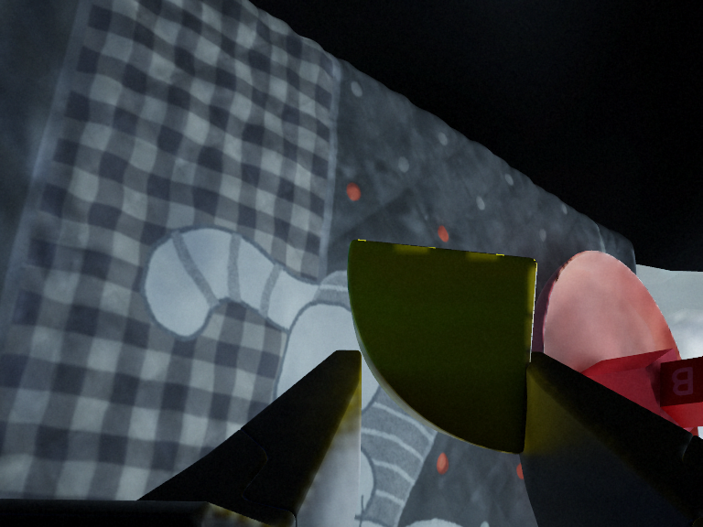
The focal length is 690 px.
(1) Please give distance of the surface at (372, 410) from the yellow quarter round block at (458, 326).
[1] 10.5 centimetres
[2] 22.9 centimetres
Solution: [2] 22.9 centimetres
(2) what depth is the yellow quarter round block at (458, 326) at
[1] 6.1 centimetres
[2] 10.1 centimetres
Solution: [2] 10.1 centimetres
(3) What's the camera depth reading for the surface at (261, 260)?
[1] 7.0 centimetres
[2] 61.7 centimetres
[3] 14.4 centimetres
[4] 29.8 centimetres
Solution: [4] 29.8 centimetres
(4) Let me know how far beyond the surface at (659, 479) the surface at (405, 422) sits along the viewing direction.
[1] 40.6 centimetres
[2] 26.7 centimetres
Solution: [2] 26.7 centimetres
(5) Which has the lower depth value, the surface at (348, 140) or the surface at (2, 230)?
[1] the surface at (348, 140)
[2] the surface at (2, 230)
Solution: [2] the surface at (2, 230)
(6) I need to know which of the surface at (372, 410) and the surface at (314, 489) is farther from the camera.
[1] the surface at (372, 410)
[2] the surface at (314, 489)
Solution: [1] the surface at (372, 410)
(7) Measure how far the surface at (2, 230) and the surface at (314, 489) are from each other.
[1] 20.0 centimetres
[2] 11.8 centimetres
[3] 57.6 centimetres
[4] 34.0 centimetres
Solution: [1] 20.0 centimetres
